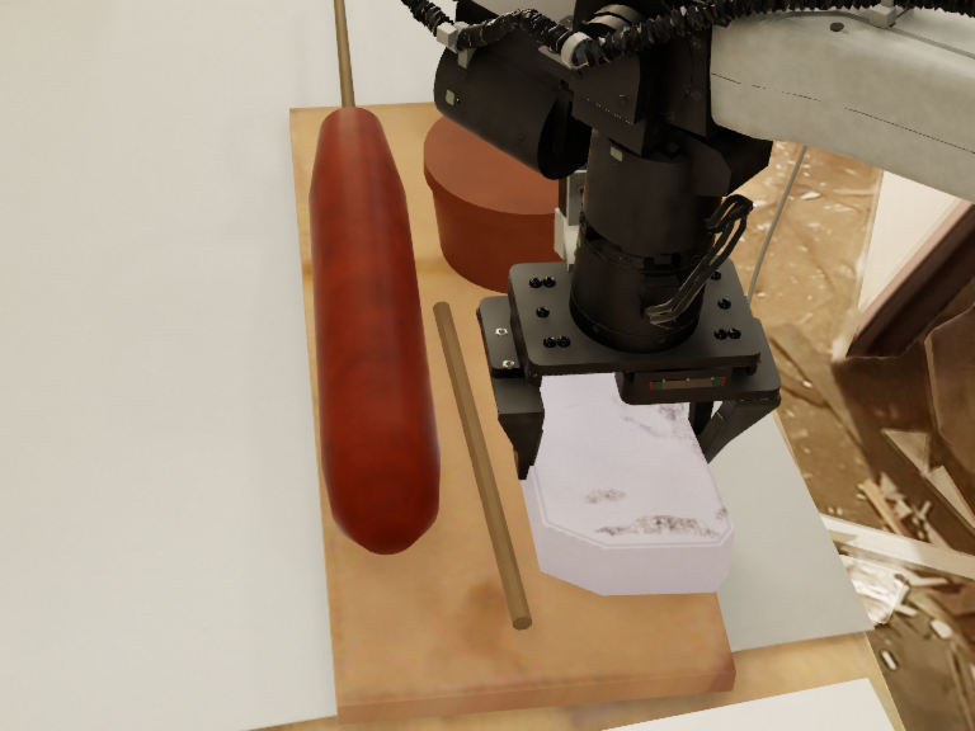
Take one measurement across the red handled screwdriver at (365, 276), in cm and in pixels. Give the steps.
Actual size ≈ 5.2 cm
Edges: (312, 279), (416, 274)
Size in pixels = √((416 − 312)² + (279 − 274)²) = 104 px
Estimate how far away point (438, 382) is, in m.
1.034
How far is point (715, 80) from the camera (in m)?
0.761
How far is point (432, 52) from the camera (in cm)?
128.2
